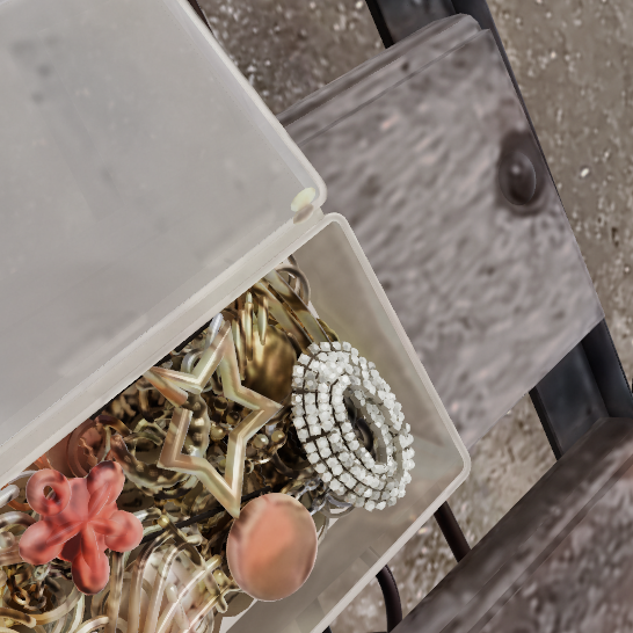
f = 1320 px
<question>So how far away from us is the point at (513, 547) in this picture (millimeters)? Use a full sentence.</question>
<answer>By my estimate, the point at (513, 547) is 361 mm from the camera.</answer>
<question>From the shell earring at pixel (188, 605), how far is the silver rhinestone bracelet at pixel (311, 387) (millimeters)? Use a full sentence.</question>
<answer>The shell earring at pixel (188, 605) and the silver rhinestone bracelet at pixel (311, 387) are 52 mm apart.</answer>
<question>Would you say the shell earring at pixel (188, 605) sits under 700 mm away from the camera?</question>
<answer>Yes</answer>
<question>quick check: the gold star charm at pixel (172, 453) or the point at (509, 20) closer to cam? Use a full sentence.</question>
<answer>Weighing the gold star charm at pixel (172, 453) against the point at (509, 20) for camera distance, the nearer is the gold star charm at pixel (172, 453).</answer>
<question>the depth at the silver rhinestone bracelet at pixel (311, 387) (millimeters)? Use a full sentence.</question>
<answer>From the lens, the silver rhinestone bracelet at pixel (311, 387) is about 287 mm away.</answer>
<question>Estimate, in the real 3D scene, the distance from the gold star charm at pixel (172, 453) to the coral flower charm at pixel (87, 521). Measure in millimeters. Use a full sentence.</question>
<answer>The distance separating the gold star charm at pixel (172, 453) and the coral flower charm at pixel (87, 521) is roughly 25 mm.</answer>
